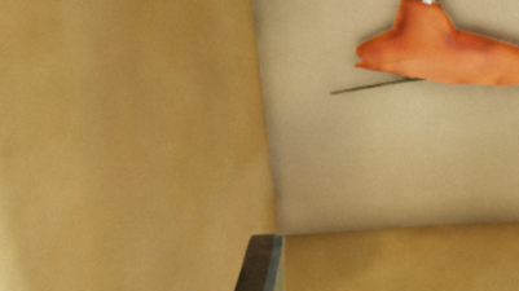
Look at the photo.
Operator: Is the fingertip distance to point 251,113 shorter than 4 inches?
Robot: no
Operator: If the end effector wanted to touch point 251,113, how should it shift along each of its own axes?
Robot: left by 3.0 inches, down by 1.0 inches and forward by 8.4 inches
